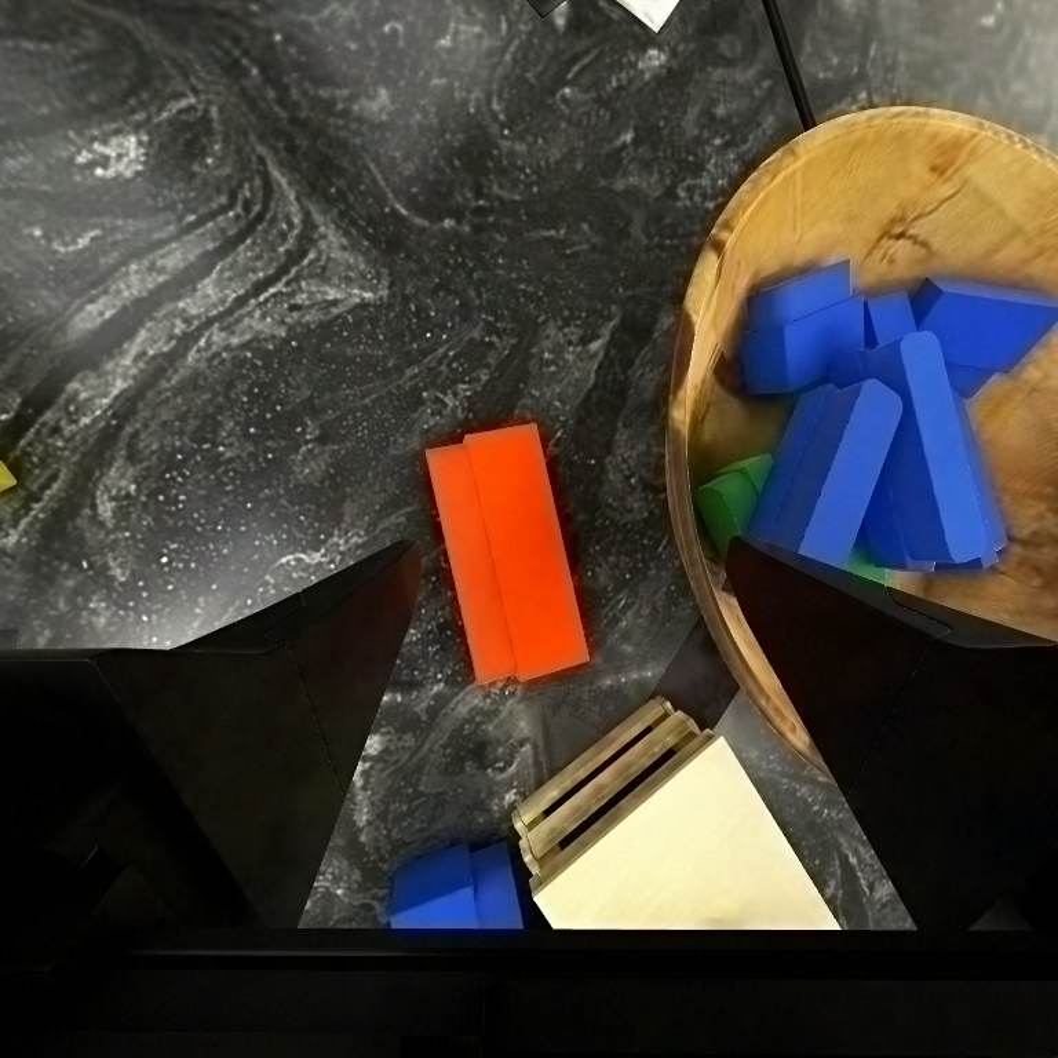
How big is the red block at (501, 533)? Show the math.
Actual size ≈ 12.7 cm
Edge pixels: (479, 432), (534, 677)
Apparent size = √((534 - 479)² + (677 - 432)²) = 251 px
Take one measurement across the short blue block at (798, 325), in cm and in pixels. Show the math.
Actual size ≈ 6.2 cm
Edge pixels: (781, 282), (819, 378)
Apparent size = √((819 - 781)² + (378 - 282)²) = 103 px
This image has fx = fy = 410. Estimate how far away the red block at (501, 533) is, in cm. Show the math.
Depth = focal length × actual size / apparent size = 410 × 12.7 / 251 = 20.7 cm
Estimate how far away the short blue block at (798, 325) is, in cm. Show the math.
Depth = focal length × actual size / apparent size = 410 × 6.2 / 103 = 24.7 cm
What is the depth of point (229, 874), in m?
0.051
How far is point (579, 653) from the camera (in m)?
0.214
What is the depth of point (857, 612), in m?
0.069
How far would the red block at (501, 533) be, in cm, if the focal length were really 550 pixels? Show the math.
Depth = focal length × actual size / apparent size = 550 × 12.7 / 251 = 27.8 cm
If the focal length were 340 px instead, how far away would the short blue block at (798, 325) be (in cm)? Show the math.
Depth = focal length × actual size / apparent size = 340 × 6.2 / 103 = 20.5 cm
